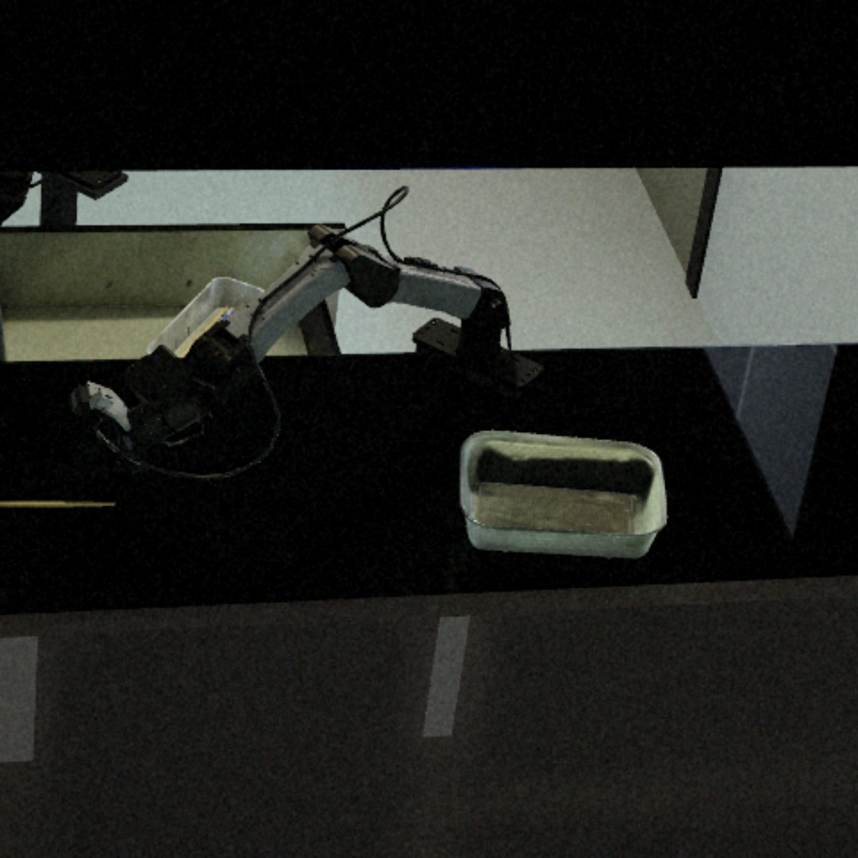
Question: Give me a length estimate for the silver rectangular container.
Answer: About 0.9 ft

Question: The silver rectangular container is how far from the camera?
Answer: About 13.4 ft

